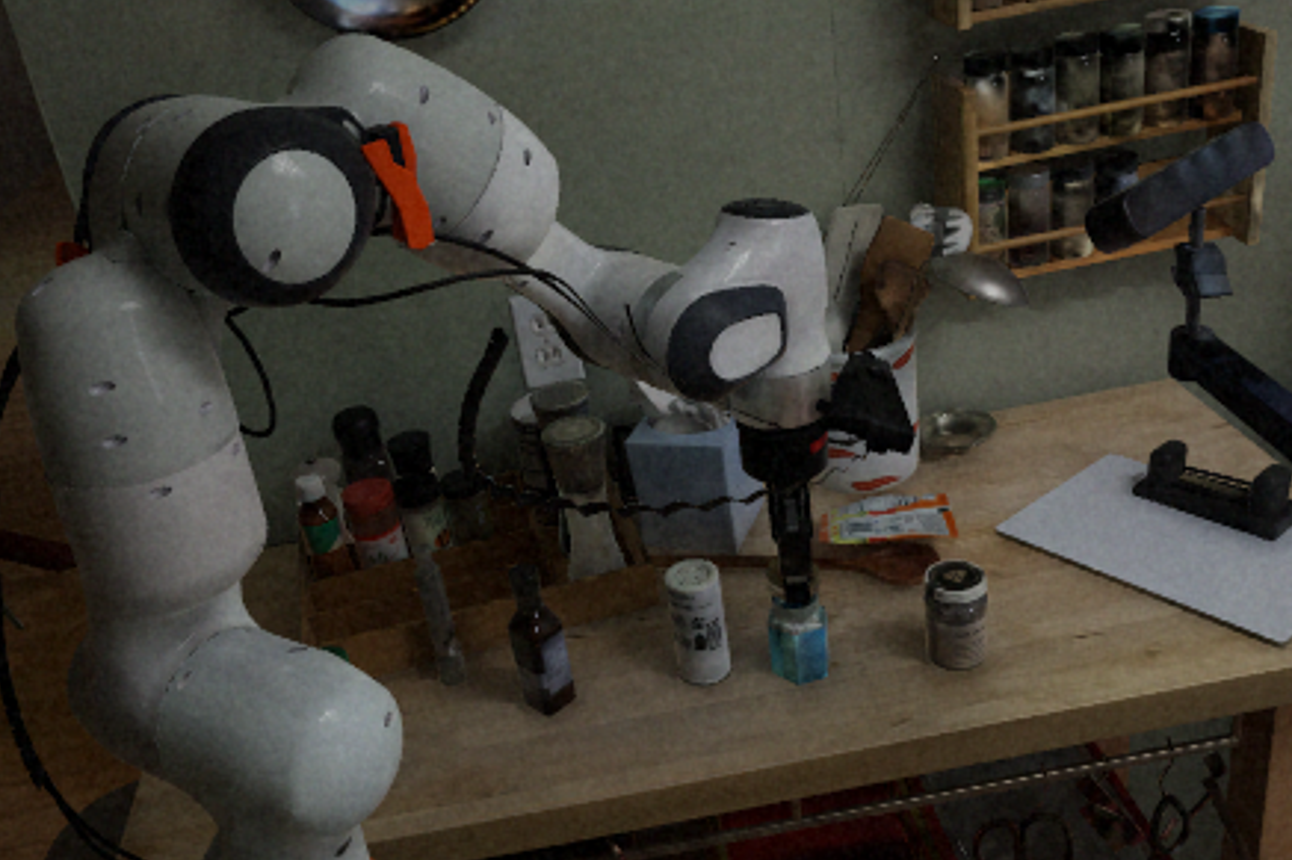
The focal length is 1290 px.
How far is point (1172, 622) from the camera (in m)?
1.169
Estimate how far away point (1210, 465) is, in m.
1.382
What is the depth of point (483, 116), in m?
0.780
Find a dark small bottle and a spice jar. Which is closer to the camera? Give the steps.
Dark small bottle: at (536, 642), depth ≈ 115.7 cm
Spice jar: at (988, 84), depth ≈ 132.2 cm
Comparison: 115.7 < 132.2
Closer to the camera: dark small bottle
